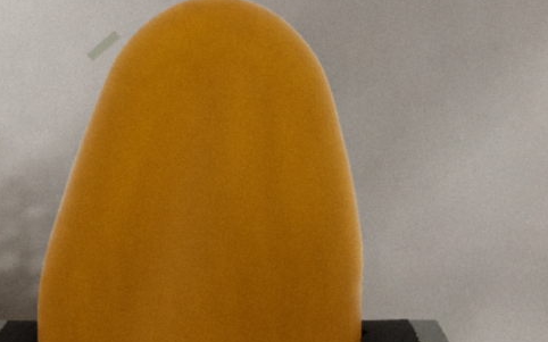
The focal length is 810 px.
Operator: Let me know the depth of the spot at pixel <310, 166>. Roughly is fine.
Robot: 12 cm
Operator: Which is the closer of the two, the spot at pixel <406, 206> or the spot at pixel <214, 138>?
Robot: the spot at pixel <214, 138>
Operator: Depth reading at the spot at pixel <541, 60>? Roughly is fine.
Robot: 23 cm
